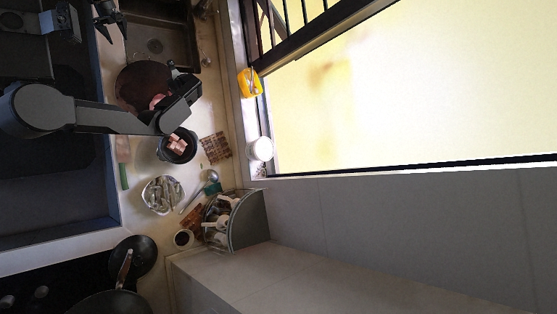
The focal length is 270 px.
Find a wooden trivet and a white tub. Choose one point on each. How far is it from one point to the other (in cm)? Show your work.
Wooden trivet: at (218, 149), depth ≈ 150.7 cm
White tub: at (266, 151), depth ≈ 139.7 cm
Offset in the image plane ≈ 27.0 cm
Depth offset = 150.7 - 139.7 = 11.0 cm
Total distance = √(offset in the image plane² + depth offset²) = √(27.0² + 11.0²) = 29.2 cm
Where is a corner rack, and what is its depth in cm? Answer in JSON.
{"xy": [251, 227], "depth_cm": 125.2}
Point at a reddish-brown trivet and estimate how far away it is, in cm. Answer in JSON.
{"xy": [194, 217], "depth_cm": 139.2}
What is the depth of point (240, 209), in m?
1.227
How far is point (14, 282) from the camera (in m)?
0.982
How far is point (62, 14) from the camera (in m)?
0.656
